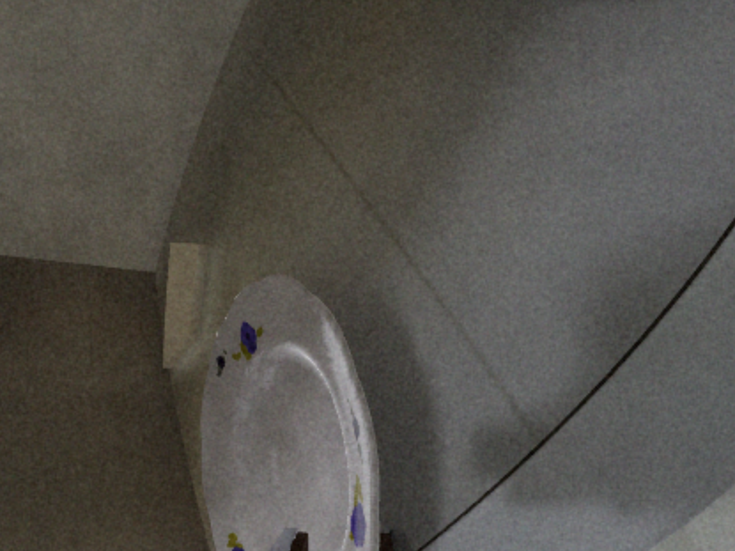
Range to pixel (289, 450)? 26.4 cm
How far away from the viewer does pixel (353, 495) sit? 18.4 cm
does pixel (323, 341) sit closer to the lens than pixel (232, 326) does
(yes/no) yes
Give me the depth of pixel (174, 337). 48.0 cm
